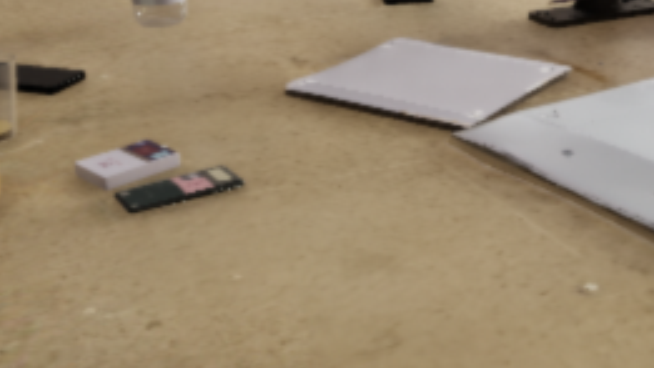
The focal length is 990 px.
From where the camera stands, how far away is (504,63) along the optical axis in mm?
1270

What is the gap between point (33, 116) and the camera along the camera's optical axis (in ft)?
3.871

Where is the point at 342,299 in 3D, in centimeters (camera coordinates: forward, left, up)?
(76.3, -1.1, -8.9)

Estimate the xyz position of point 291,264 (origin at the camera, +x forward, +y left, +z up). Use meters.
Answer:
(0.817, 0.029, -0.066)

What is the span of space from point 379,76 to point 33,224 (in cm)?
49.9

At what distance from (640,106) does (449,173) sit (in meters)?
0.244

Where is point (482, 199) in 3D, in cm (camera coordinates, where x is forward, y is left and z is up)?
(93.0, -14.2, -1.4)

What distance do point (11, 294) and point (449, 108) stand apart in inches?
21.42

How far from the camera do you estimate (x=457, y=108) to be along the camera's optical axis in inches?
44.04

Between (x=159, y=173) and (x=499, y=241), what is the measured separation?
356mm

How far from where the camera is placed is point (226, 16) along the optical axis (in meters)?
1.616

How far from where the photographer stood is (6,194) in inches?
37.93

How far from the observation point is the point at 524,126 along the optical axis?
105.7 centimetres

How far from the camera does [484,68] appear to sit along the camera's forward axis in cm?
125.1

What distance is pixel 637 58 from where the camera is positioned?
1.328 metres

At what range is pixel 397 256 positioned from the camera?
827 mm
